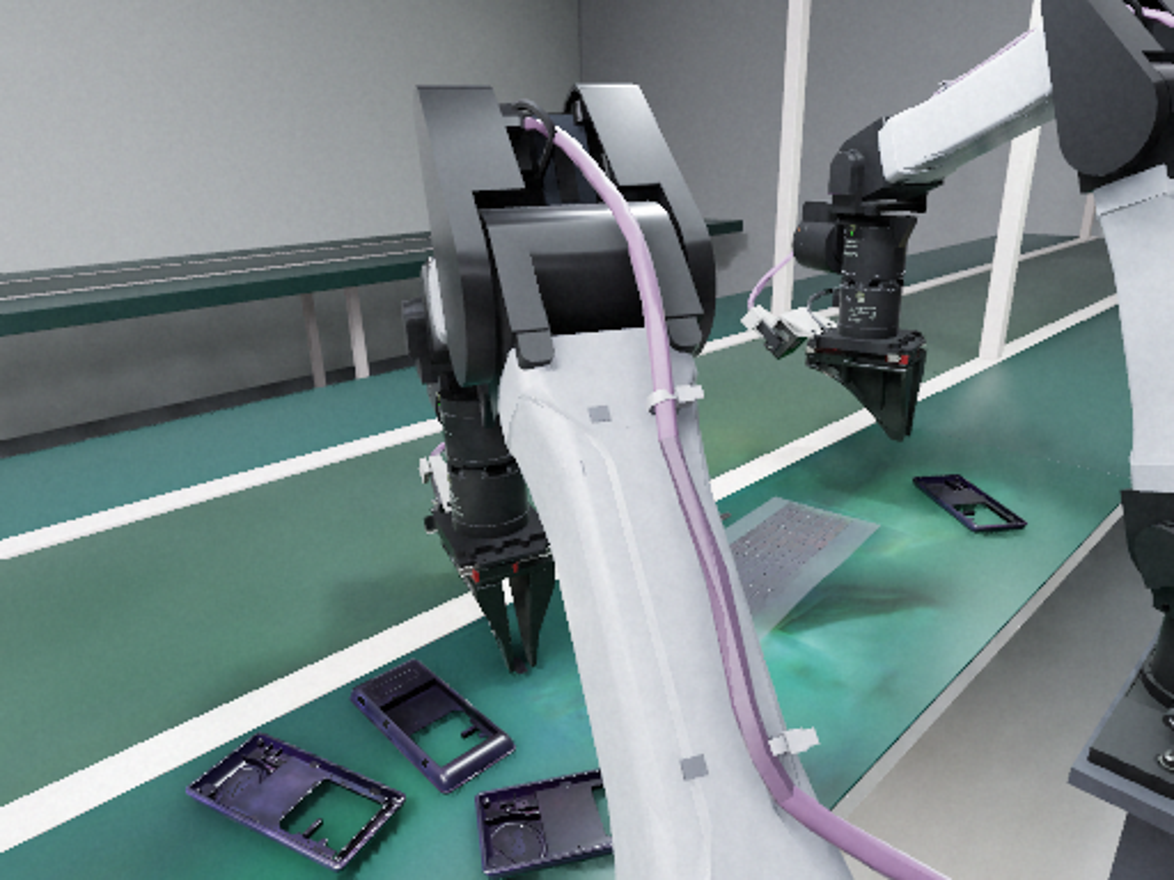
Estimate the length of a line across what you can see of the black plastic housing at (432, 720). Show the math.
Actual size ≈ 5.6 cm
Edges: (401, 752), (459, 694)
Size in the image = sqrt((459 - 401)^2 + (752 - 694)^2) = 82 px
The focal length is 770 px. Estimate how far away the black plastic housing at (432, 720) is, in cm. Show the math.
Distance = focal length * actual size / size in the image = 770 * 5.6 / 82 = 52.6 cm
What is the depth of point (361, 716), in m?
0.531
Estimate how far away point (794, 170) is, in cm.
153.7
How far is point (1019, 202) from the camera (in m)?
1.251
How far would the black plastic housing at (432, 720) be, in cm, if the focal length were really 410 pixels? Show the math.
Distance = focal length * actual size / size in the image = 410 * 5.6 / 82 = 28.0 cm
